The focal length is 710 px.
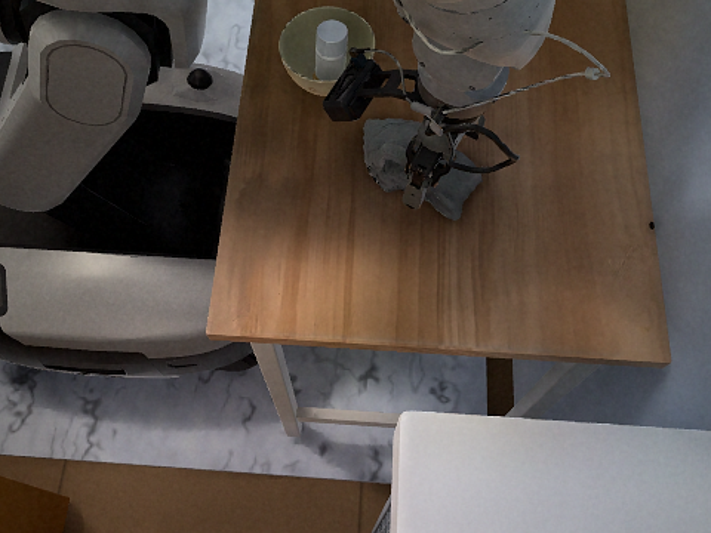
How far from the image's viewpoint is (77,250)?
1195 mm

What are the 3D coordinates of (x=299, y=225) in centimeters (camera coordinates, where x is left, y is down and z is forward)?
(6.4, -4.7, 81.6)

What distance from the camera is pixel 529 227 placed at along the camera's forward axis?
0.819m

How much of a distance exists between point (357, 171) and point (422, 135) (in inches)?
6.06

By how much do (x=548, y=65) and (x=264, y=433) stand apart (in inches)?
35.42

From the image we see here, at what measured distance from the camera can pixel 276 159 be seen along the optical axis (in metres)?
0.852

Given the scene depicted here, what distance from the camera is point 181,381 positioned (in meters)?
1.481

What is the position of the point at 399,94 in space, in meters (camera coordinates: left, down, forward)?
(-0.041, -0.164, 0.682)

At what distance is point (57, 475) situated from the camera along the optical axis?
140.9 cm

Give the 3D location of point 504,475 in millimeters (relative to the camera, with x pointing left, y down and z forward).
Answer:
(-89, 126, 434)

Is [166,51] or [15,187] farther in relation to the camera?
[15,187]

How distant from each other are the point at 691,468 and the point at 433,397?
1.050 meters

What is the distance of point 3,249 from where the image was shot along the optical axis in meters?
1.194

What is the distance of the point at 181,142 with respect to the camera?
4.553 feet

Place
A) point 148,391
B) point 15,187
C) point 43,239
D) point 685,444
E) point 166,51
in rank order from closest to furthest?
point 685,444 < point 166,51 < point 15,187 < point 43,239 < point 148,391

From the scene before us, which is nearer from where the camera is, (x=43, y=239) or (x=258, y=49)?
(x=258, y=49)

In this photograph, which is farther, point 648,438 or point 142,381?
point 142,381

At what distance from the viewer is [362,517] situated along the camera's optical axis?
139.0 cm

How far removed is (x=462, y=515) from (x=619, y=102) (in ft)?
2.087

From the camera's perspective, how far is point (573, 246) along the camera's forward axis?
810mm

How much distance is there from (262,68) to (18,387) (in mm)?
959

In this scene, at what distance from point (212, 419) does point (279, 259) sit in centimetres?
75.5

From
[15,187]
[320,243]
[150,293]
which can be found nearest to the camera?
[320,243]
